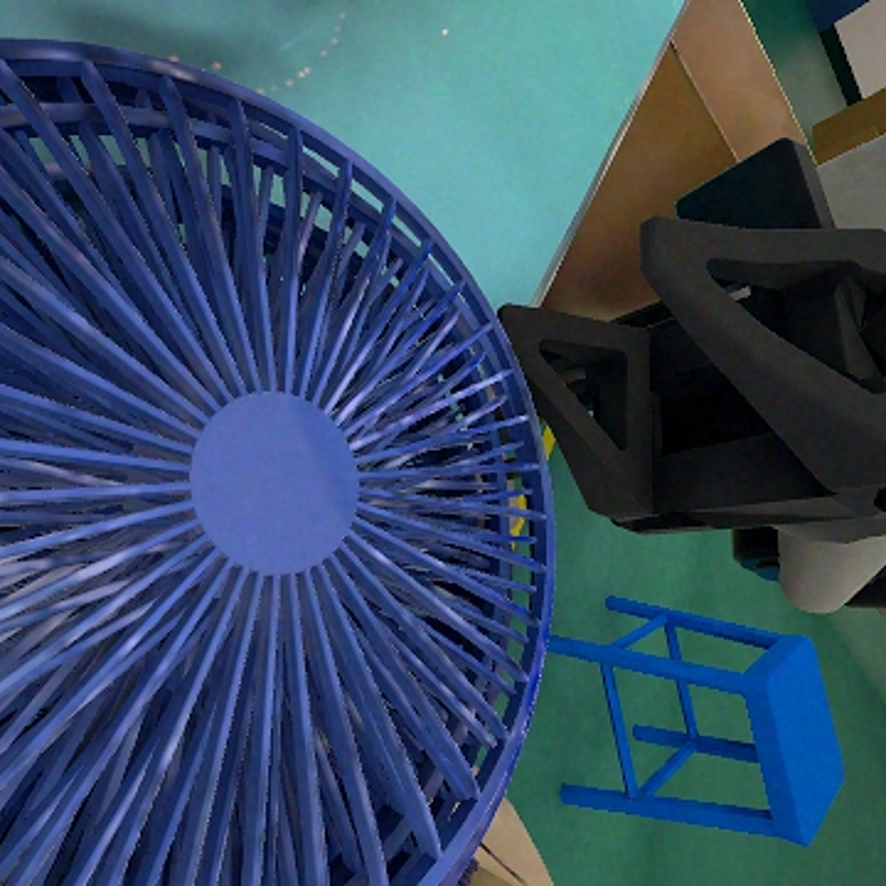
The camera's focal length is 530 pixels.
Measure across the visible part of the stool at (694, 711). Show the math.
True size ~ 42.1 cm
Endpoints: (675, 821), (712, 617)
Apparent size = sqrt((712 - 675)**2 + (821 - 617)**2) = 207 px
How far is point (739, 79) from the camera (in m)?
1.01
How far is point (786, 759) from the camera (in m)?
0.88
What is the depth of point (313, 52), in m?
0.17
